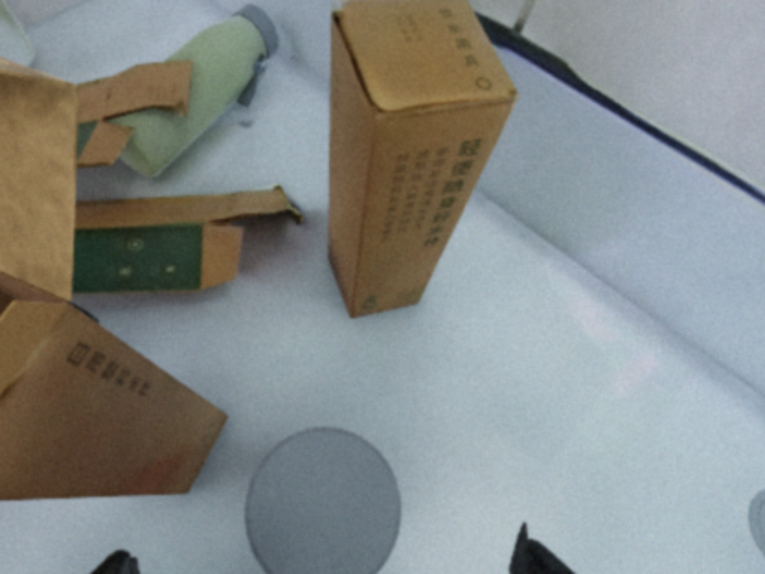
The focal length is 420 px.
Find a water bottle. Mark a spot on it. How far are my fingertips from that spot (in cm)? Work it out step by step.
Where the fingertips would meet: pixel (329, 565), depth ≈ 9.0 cm
Water bottle: pixel (319, 497), depth ≈ 11.7 cm
Ahead = object depth - fingertip depth = 11.7 - 9.0 = 2.7 cm
Right of the fingertips ≈ -0.4 cm
Down from the fingertips ≈ -0.3 cm
Straight-line distance = sqrt(ahead^2 + right^2 + down^2) = sqrt(2.7^2 + (-0.4)^2 + (-0.3)^2) = 2.7 cm
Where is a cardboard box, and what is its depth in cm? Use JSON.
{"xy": [114, 247], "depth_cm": 32.5}
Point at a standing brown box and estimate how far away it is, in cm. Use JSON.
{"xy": [399, 107], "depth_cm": 16.1}
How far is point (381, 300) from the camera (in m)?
0.331
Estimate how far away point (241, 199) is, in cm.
37.5
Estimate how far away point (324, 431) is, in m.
0.123
